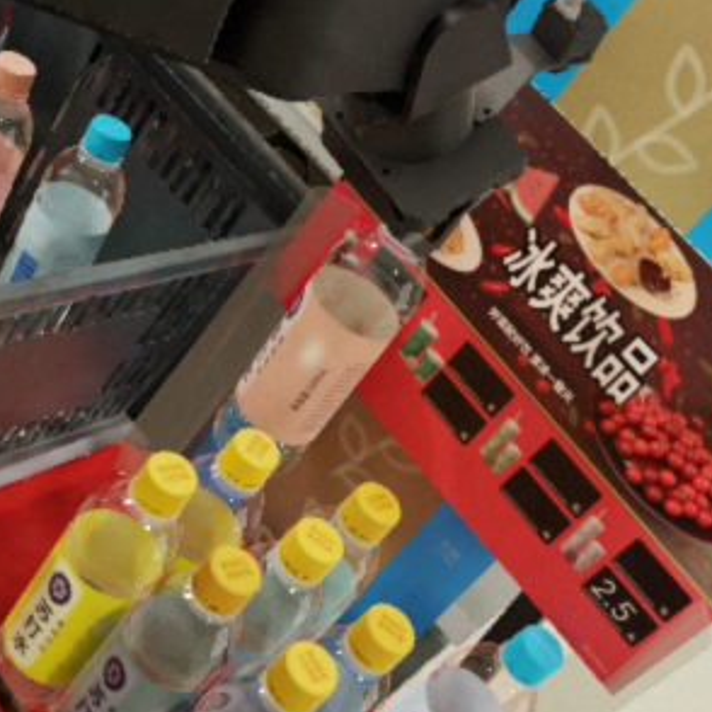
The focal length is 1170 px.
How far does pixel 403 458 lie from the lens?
0.804 m

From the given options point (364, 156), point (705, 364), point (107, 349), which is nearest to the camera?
point (364, 156)

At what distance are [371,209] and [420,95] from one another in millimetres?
234

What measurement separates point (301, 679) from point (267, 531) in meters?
0.331

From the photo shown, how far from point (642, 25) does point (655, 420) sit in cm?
20.9

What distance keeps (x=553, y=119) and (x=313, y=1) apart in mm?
248

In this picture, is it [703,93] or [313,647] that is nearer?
[313,647]

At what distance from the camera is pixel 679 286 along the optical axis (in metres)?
0.618

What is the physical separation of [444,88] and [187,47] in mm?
113

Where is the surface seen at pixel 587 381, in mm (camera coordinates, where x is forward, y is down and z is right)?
(654, 14, 127)

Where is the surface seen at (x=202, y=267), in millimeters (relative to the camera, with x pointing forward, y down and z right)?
(716, -54, -95)

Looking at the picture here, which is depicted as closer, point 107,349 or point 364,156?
point 364,156

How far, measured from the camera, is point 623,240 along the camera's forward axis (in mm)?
632

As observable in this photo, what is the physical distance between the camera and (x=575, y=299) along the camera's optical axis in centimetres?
65.2

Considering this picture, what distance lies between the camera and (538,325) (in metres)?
0.667

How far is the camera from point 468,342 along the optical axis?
0.694 meters

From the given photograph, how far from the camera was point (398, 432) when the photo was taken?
2.398 feet

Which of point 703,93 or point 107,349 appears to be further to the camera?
point 107,349

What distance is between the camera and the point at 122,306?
2.407ft

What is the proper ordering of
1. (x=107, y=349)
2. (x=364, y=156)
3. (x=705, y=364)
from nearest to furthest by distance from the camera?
(x=364, y=156) < (x=705, y=364) < (x=107, y=349)

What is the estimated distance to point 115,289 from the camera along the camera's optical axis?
0.661 metres

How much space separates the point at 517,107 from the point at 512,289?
0.330ft

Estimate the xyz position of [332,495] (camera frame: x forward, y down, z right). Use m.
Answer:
(0.847, 0.101, -0.017)
